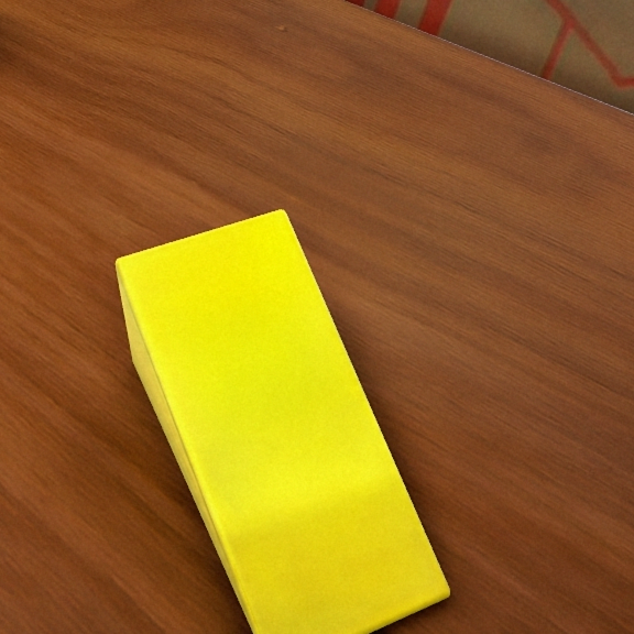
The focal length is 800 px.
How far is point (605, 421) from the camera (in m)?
0.14
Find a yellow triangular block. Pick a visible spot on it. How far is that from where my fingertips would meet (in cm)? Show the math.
Where the fingertips would meet: at (252, 577), depth ≈ 7.0 cm
Yellow triangular block: at (268, 472), depth ≈ 11.7 cm
Forward = object depth - fingertip depth = 11.7 - 7.0 = 4.7 cm
Right of the fingertips ≈ 0.4 cm
Down from the fingertips ≈ 0.0 cm
Distance = sqrt(forward^2 + right^2 + down^2) = sqrt(4.7^2 + 0.4^2 + 0.0^2) = 4.7 cm
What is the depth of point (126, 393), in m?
0.14
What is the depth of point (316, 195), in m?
0.18
